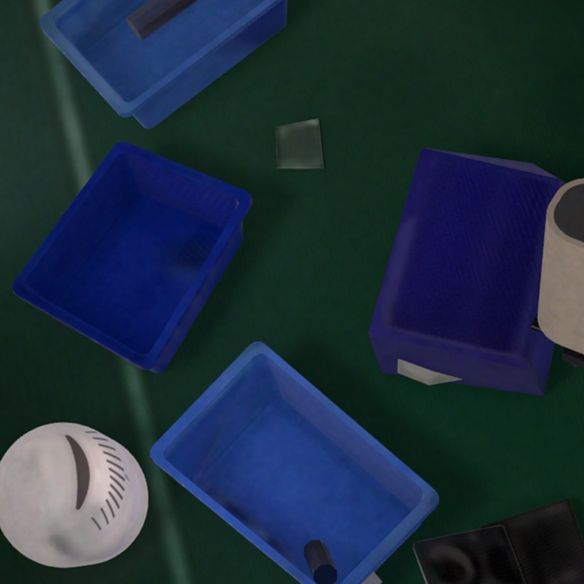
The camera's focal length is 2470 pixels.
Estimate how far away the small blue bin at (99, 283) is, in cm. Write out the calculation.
Actual span ~ 12.0 cm
Edge pixels: (83, 335), (185, 165)
Span in the image = sqrt((185 - 83)**2 + (335 - 165)**2) = 198 px
Distance from the camera = focal length * actual span / span in the image = 2470 * 12.0 / 198 = 149.7 cm
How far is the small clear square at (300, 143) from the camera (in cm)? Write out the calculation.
Actual span ~ 2.8 cm
Edge pixels: (276, 145), (320, 143)
Span in the image = sqrt((320 - 276)**2 + (145 - 143)**2) = 44 px
Distance from the camera = focal length * actual span / span in the image = 2470 * 2.8 / 44 = 157.2 cm
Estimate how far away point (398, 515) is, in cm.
142.1
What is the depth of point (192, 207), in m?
1.504
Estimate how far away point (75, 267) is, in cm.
150.3
